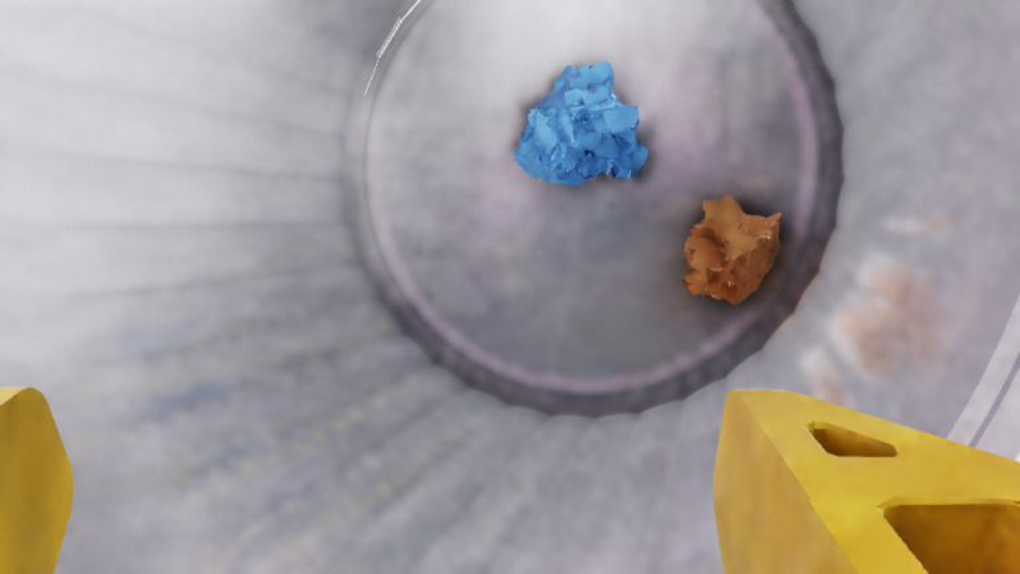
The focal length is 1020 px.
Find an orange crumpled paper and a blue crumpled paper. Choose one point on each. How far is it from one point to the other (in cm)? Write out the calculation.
Orange crumpled paper: pixel (723, 254), depth: about 36.1 cm
Blue crumpled paper: pixel (554, 138), depth: about 36.7 cm
Offset in the image plane: about 7.3 cm
Depth offset = 36.7 - 36.1 = 0.6 cm
Total distance = sqrt(offset in the image plane^2 + depth offset^2) = sqrt(7.3^2 + 0.6^2) = 7.3 cm
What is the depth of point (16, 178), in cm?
24.6
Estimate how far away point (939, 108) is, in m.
0.213
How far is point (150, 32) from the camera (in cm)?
28.8
